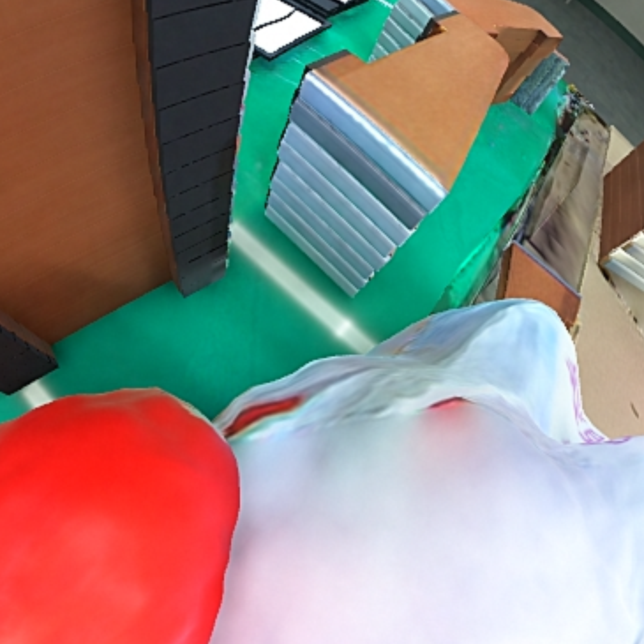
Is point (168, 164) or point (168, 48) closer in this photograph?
point (168, 48)

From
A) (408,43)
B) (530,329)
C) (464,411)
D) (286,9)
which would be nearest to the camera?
(464,411)

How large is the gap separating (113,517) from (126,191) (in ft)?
0.39

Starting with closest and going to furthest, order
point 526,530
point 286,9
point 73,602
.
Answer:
point 73,602 → point 526,530 → point 286,9

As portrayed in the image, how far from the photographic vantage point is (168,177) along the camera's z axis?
0.13 m

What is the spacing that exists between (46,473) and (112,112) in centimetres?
9.9

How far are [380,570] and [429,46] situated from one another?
236 millimetres

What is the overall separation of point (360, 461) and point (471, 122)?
6.37 inches

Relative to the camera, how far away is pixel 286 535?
9.6 cm

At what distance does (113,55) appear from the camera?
0.09m

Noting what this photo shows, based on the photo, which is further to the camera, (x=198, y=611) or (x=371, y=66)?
(x=371, y=66)

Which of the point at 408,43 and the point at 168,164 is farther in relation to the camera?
the point at 408,43

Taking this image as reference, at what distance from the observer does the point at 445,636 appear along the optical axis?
2.67 inches

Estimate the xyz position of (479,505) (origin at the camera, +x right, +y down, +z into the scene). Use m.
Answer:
(0.034, 0.041, 0.084)

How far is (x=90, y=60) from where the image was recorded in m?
0.08

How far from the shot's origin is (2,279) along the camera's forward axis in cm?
13.3

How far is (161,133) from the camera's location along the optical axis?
11.0 centimetres

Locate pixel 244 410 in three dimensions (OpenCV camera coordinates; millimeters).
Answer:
(-27, 31, 147)

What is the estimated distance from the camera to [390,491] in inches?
3.77

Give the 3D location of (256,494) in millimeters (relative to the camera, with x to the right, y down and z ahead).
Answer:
(-18, 48, 111)

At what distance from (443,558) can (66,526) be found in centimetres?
7.5

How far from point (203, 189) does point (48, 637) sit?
0.15 meters

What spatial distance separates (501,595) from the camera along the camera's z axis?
71 mm
